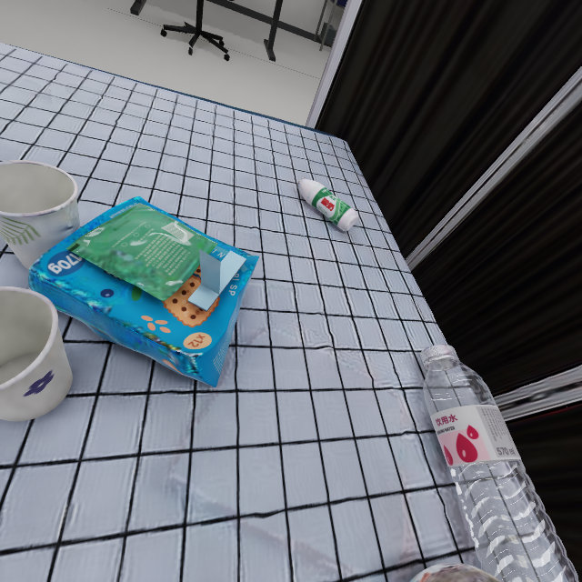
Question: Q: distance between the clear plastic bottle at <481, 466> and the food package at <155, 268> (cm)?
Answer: 33.2 cm

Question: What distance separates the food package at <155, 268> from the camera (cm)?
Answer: 25.9 cm

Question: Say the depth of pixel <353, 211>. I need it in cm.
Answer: 46.2 cm

